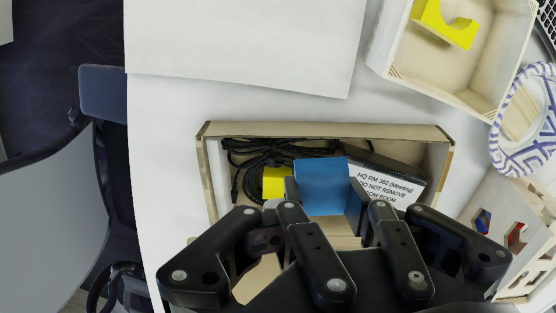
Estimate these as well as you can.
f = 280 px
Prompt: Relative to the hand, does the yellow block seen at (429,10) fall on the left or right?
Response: Hmm, right.

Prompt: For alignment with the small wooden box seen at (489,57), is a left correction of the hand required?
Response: no

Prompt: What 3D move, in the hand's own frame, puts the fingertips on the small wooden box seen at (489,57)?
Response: It's 19.5 cm right, 10.3 cm up and 7.5 cm forward.

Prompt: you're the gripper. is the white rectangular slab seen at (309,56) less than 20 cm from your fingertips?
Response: yes

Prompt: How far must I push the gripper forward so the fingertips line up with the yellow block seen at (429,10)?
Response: Estimated 6.1 cm.

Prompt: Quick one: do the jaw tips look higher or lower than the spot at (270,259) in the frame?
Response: The jaw tips are higher in the frame.

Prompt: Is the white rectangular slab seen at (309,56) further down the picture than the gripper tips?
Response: No.

